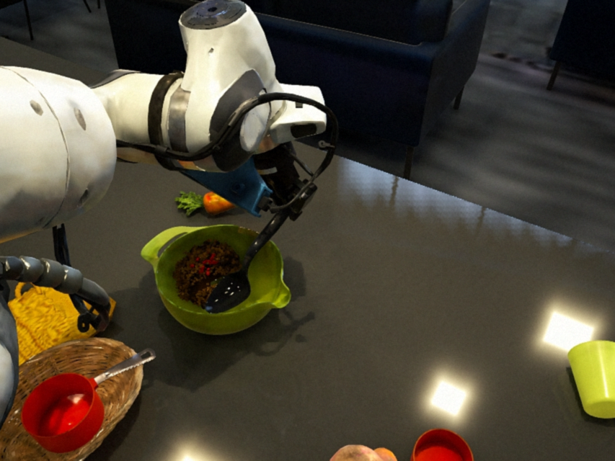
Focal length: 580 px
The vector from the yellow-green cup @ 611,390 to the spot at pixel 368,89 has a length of 1882 millimeters.
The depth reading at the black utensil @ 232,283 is 881 millimeters.
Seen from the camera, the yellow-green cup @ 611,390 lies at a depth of 745 millimeters.
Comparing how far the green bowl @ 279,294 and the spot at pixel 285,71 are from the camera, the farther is the spot at pixel 285,71.
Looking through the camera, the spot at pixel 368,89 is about 2443 millimeters away.
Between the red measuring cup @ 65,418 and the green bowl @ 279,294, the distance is 321 millimeters.
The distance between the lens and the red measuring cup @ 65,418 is 759 millimeters.
